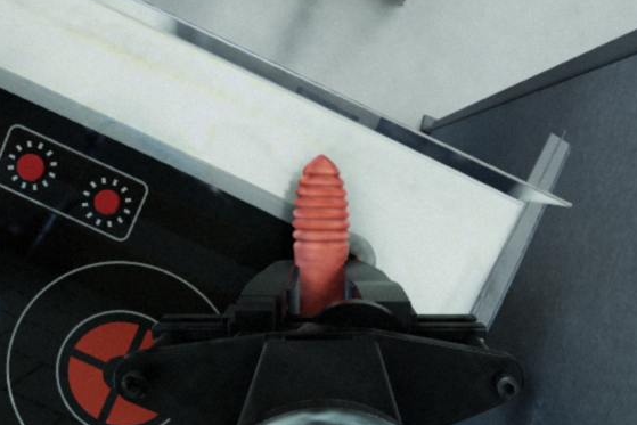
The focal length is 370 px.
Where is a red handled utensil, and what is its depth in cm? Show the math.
Pixel: (332, 247)
Edge pixels: (292, 234), (349, 234)
Size in the image = 349 - 292 = 57 px
Physical size ≈ 2.3 cm
Distance from the camera = focal length · physical size / size in the image = 370 · 2.3 / 57 = 14.9 cm
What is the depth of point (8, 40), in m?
0.166
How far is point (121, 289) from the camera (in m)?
0.168
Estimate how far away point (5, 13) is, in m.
0.165
